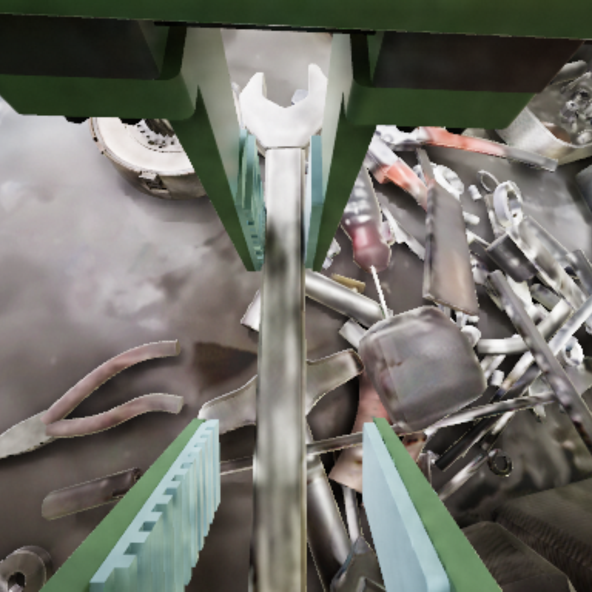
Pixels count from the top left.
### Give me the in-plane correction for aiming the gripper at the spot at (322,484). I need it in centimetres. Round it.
2 centimeters to the right, 8 centimeters down

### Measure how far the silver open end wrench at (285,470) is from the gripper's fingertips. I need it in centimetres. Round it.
1 centimeter

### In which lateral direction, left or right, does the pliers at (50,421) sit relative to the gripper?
left

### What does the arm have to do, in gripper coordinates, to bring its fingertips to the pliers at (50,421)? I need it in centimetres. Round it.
16 centimeters to the left, 4 centimeters down, 11 centimeters forward

